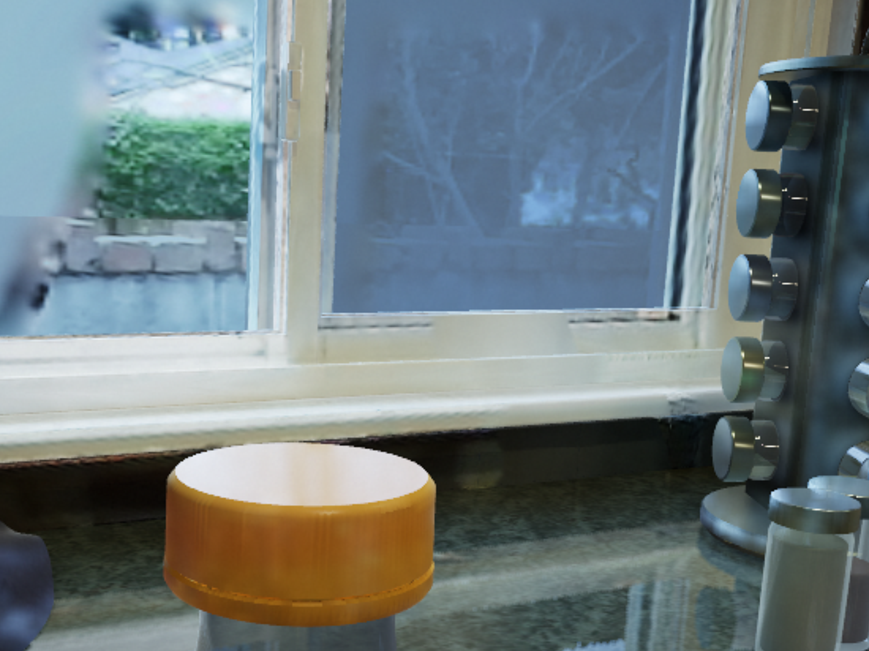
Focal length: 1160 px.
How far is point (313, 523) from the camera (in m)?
0.203
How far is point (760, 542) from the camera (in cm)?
78.3
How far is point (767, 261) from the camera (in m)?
0.789
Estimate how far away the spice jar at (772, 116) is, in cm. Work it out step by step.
True span ≈ 4.9 cm
Edges: (746, 116), (816, 116)
Apparent span = 816 − 746 = 70 px
Distance from the camera = focal length × true span ÷ apparent span = 1160 × 4.9 ÷ 70 = 81.2 cm
